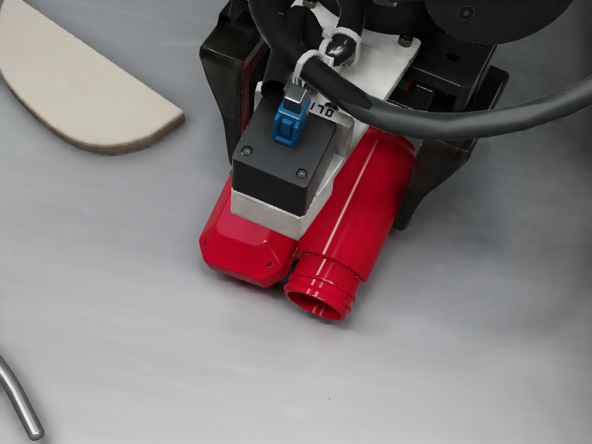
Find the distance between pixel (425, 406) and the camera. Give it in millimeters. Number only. 744
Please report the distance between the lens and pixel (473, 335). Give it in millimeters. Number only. 755
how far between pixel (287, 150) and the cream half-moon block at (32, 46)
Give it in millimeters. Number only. 220
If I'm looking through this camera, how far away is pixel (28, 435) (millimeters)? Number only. 729
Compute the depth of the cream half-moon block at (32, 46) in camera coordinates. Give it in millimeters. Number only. 798
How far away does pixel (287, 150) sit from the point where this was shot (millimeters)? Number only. 620
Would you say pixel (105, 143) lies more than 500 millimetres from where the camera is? Yes
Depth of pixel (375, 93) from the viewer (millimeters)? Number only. 657
